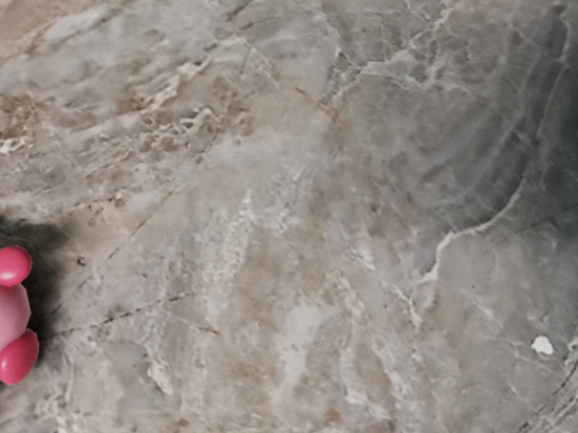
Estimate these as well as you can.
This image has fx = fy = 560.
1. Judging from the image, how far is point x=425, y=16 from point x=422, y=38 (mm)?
14 millimetres.
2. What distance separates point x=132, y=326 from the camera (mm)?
257 millimetres.
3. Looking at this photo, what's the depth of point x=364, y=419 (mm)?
233 millimetres.
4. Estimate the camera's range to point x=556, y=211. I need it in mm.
246 millimetres.
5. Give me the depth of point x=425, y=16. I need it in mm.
285 millimetres.
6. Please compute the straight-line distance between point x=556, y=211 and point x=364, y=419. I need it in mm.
126 millimetres.
